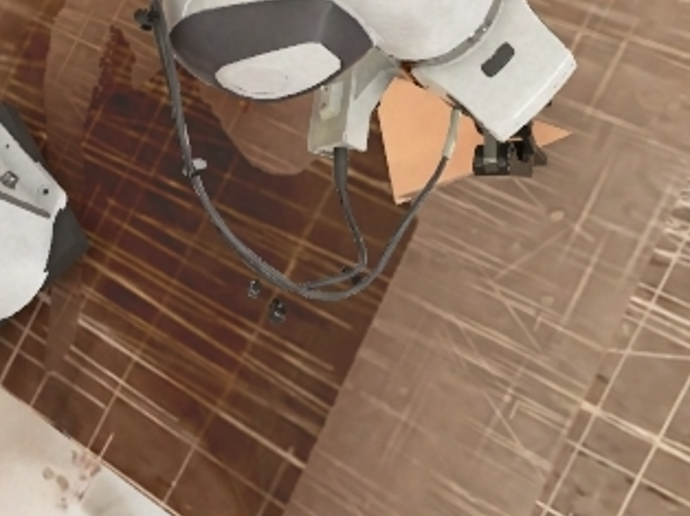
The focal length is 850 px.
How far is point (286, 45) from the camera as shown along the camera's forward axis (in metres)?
0.45

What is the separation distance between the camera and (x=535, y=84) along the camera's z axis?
1.573 feet

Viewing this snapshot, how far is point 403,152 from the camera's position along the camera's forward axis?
0.75 meters

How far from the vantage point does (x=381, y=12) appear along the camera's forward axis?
1.460 feet

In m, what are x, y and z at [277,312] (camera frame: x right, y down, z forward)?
(-0.031, 0.028, 0.432)

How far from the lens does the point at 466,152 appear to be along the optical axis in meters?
0.72

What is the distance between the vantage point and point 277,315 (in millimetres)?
432

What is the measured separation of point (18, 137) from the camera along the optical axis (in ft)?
3.04

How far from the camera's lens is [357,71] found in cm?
56.7

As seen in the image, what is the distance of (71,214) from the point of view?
0.89 m
